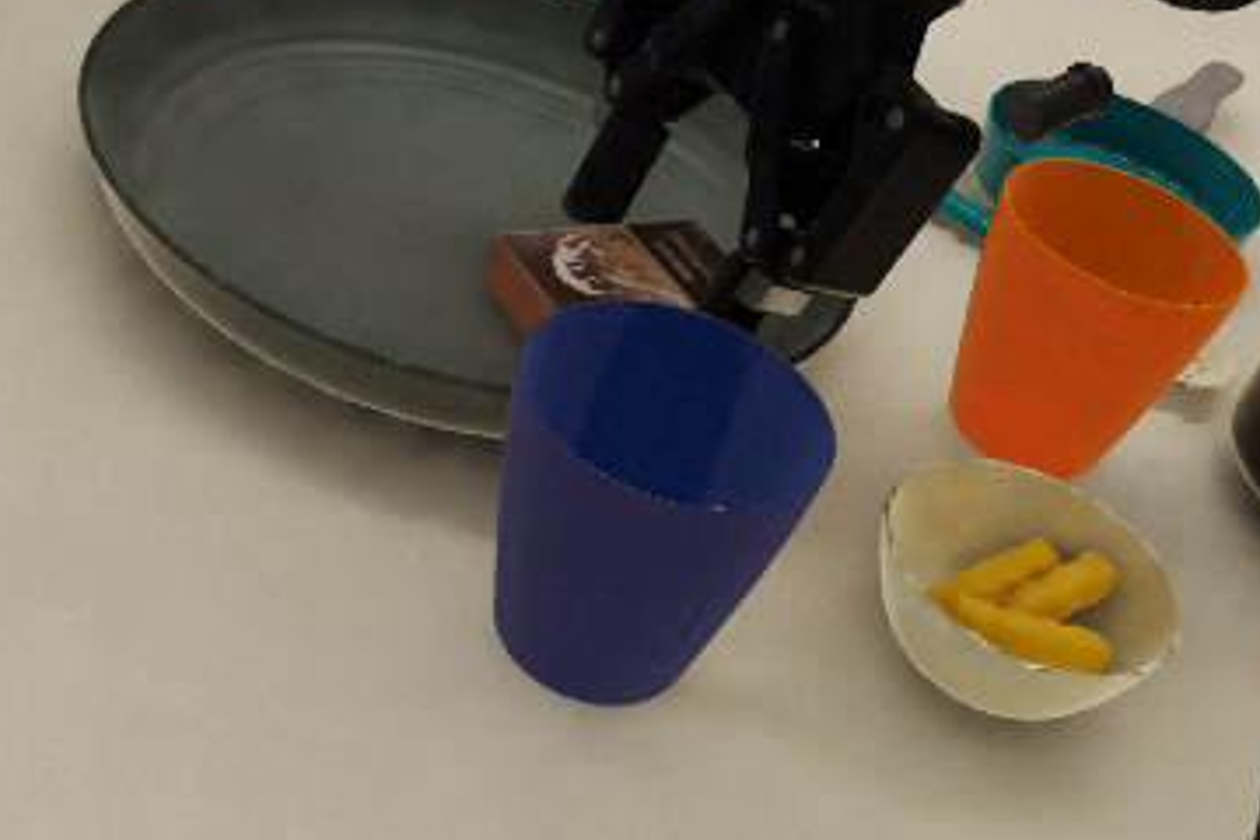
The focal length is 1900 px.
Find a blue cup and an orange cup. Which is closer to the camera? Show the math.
Blue cup: pixel (736, 418), depth ≈ 48.1 cm
Orange cup: pixel (1100, 320), depth ≈ 54.7 cm
Comparison: 48.1 < 54.7
Closer: blue cup
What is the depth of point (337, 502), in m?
0.506
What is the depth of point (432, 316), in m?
0.571
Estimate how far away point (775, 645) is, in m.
0.507
